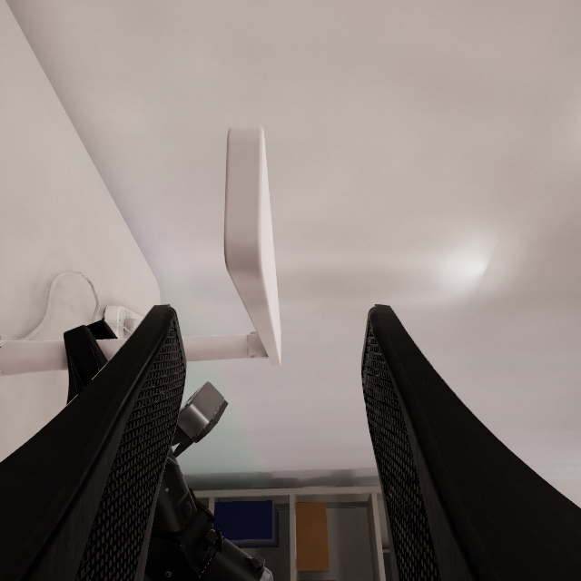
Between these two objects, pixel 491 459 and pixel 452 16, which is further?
pixel 452 16

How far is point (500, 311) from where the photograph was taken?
120.5 cm

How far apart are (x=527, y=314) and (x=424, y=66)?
801mm

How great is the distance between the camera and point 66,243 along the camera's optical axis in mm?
683

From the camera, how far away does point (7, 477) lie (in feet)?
0.210

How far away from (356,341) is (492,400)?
72.1 cm

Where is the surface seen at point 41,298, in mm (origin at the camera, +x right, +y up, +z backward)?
(-330, -10, -612)

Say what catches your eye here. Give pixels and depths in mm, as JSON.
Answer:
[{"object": "white power cord", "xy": [93, 289], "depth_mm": 685}, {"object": "white desk lamp", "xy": [259, 276], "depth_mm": 110}]

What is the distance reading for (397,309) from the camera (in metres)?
1.189

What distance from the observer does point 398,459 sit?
0.277ft

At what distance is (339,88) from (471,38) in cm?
18.9

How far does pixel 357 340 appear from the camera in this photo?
1324mm

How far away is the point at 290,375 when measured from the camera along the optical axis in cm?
150.9

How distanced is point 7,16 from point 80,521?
707mm

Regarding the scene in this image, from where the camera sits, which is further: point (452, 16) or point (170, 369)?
point (452, 16)

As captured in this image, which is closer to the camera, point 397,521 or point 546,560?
point 546,560

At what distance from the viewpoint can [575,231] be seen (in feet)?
3.135

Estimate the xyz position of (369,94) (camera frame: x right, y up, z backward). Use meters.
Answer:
(0.119, 0.296, -0.699)
